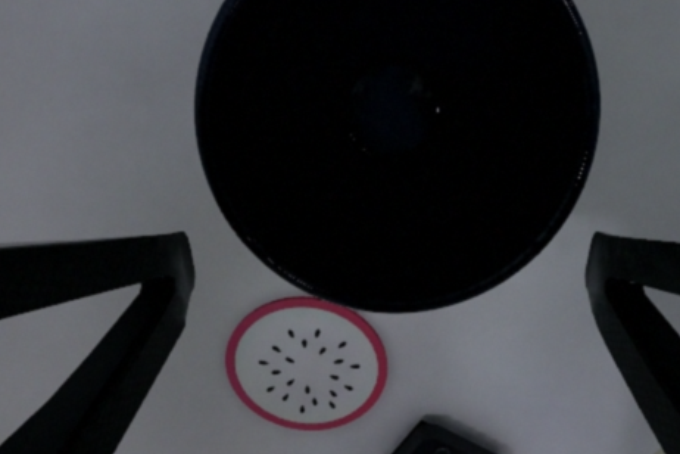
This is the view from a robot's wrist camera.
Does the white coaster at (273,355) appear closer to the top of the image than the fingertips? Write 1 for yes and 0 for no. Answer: 0
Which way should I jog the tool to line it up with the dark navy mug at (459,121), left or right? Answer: right
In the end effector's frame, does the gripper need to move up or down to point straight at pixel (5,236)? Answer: down
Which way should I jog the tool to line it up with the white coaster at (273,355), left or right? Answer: left
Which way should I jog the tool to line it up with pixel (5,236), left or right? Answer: left
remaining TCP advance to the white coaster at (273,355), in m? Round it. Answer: 0.10 m
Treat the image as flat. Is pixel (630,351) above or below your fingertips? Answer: below
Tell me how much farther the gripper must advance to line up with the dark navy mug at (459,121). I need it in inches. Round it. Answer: 3 in
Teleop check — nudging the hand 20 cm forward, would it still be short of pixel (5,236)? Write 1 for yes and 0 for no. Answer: 0
